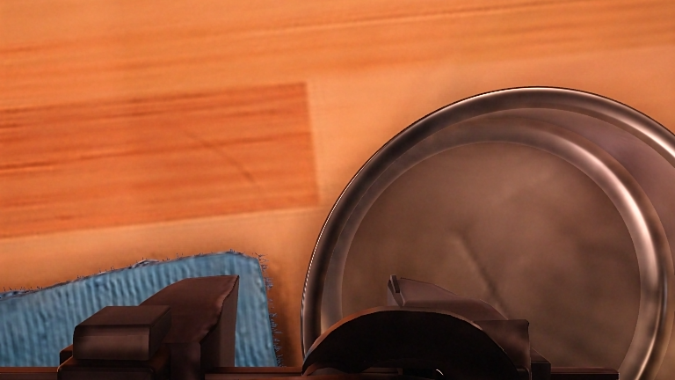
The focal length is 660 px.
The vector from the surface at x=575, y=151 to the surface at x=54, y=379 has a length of 13cm.
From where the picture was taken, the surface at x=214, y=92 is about 16cm away.
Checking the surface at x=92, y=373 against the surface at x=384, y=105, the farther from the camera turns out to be the surface at x=384, y=105.
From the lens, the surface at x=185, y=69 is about 16cm away.
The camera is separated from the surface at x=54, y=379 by 10cm.
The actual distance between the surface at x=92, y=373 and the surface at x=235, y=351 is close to 7cm.
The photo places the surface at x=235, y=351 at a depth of 16cm.
